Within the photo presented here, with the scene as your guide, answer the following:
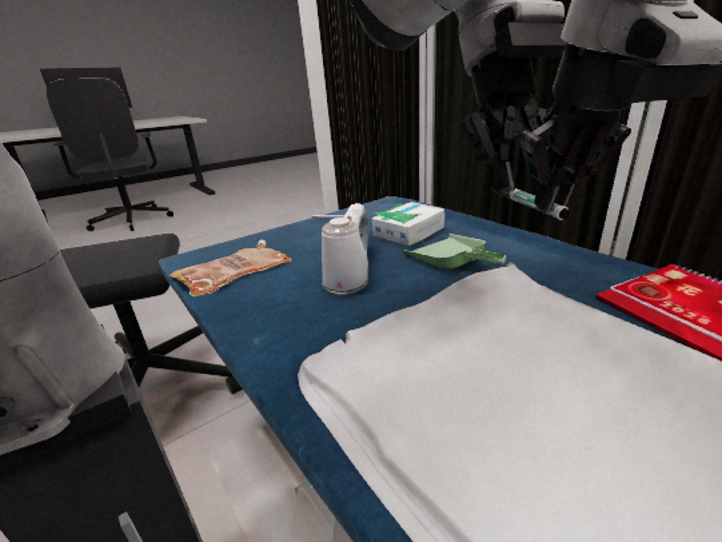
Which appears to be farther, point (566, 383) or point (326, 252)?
point (326, 252)

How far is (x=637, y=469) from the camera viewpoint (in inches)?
11.89

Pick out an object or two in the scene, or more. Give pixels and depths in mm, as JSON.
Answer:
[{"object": "green dustpan", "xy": [457, 248], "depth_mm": 727}, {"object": "white box", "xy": [413, 235], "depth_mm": 759}, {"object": "orange drink pouch", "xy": [231, 267], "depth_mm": 700}, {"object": "white steamer", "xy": [351, 271], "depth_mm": 598}]

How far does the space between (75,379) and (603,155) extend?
0.594 metres

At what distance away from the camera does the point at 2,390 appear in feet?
1.200

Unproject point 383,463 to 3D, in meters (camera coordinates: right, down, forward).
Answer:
(0.020, 0.165, 0.335)

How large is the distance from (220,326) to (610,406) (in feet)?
1.565

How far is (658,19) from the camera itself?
0.271m

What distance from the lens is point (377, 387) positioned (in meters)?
0.409

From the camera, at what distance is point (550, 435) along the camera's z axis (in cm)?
33.7

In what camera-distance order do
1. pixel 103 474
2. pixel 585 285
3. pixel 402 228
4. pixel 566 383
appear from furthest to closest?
1. pixel 402 228
2. pixel 585 285
3. pixel 103 474
4. pixel 566 383

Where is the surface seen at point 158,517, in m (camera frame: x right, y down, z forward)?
(-0.248, 0.304, 0.500)

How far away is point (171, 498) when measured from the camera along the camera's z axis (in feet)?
1.648

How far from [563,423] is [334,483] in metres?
0.213

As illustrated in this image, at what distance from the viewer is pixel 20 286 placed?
14.22 inches

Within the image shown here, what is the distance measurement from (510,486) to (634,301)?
364 millimetres

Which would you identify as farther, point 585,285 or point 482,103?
point 585,285

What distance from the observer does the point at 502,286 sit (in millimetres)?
553
